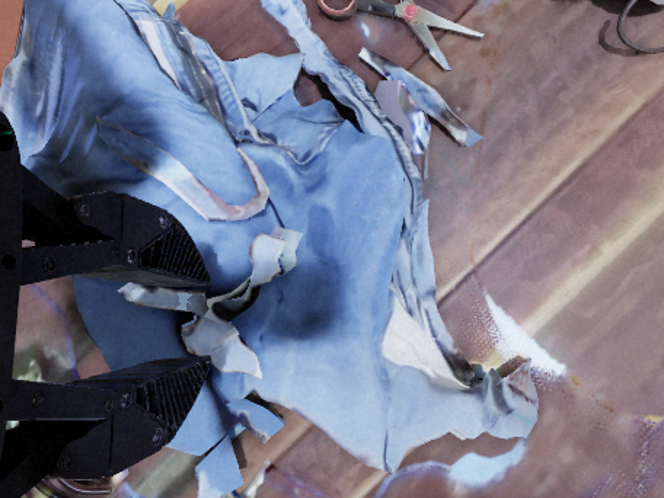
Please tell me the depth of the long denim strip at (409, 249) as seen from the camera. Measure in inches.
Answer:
10.8
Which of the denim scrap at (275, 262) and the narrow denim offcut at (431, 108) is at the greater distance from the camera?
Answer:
narrow denim offcut
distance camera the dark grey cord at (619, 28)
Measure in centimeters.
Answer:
27.3
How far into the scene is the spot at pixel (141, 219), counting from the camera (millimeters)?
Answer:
132
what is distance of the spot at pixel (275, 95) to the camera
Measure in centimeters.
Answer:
30.5
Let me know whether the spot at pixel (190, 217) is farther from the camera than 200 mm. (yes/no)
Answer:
yes
